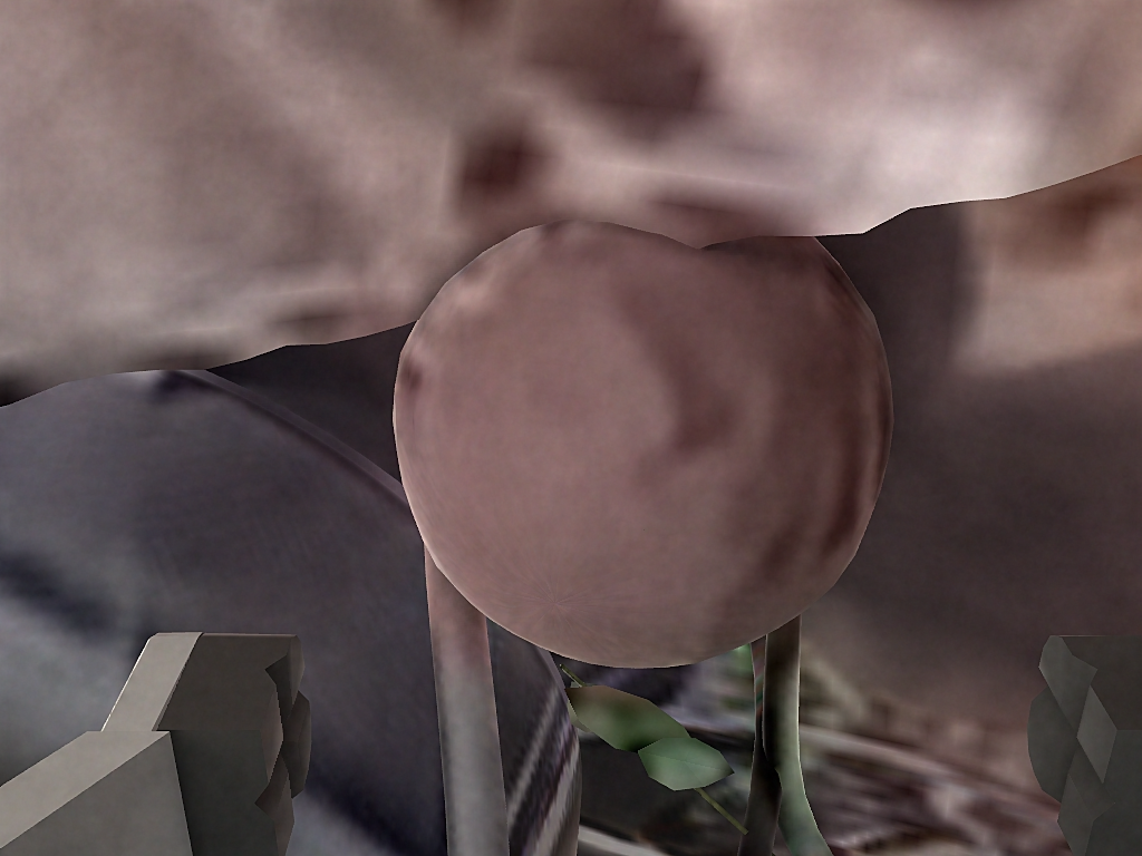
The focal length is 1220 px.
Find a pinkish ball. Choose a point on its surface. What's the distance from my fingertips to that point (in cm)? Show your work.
Where the fingertips would meet: pixel (670, 677), depth ≈ 13.2 cm
Pinkish ball: pixel (622, 438), depth ≈ 14.2 cm
Ahead = object depth - fingertip depth = 14.2 - 13.2 = 1.0 cm
Right of the fingertips ≈ -0.5 cm
Down from the fingertips ≈ -2.6 cm
Distance = √(ahead² + right² + down²) = √(1.0² + (-0.5)² + (-2.6)²) = 2.8 cm
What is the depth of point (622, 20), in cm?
13.4
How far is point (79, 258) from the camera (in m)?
0.131
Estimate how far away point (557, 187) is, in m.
0.154
